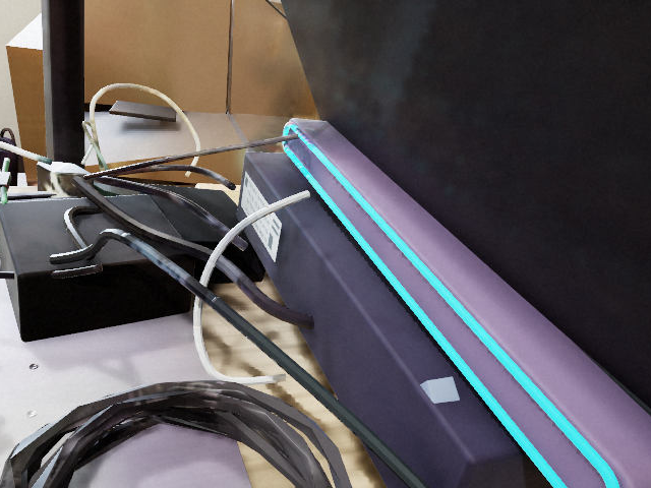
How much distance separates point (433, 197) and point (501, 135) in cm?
9.7

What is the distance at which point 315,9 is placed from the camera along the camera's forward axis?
0.35 meters

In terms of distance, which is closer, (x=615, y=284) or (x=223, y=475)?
(x=615, y=284)

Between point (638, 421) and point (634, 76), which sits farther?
point (638, 421)

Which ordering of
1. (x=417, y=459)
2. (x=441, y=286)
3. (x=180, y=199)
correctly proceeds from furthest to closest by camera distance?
(x=180, y=199) → (x=441, y=286) → (x=417, y=459)

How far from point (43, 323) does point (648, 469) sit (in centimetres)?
33.5

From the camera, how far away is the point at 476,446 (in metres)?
0.22

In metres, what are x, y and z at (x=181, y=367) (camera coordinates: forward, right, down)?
(0.363, -0.095, 0.081)

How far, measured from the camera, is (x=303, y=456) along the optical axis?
0.28 metres

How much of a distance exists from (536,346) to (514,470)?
5.1 centimetres

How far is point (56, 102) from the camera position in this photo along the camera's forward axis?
0.52 meters

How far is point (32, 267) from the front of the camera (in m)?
0.34

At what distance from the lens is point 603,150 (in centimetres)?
17.0

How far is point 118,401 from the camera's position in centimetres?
28.7

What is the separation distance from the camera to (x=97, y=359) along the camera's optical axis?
0.35 m

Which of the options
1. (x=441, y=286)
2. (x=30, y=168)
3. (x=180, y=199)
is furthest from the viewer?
(x=30, y=168)

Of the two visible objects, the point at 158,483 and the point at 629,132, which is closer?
the point at 629,132

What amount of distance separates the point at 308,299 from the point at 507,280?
0.419ft

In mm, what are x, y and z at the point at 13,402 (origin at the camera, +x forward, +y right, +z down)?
(313, -177, 90)

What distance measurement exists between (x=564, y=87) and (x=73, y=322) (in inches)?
12.77

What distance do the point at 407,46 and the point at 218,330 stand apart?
0.847ft

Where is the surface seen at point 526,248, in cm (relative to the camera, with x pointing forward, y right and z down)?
(24.3, 8.8, 0.2)

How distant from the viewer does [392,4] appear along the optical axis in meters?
0.25
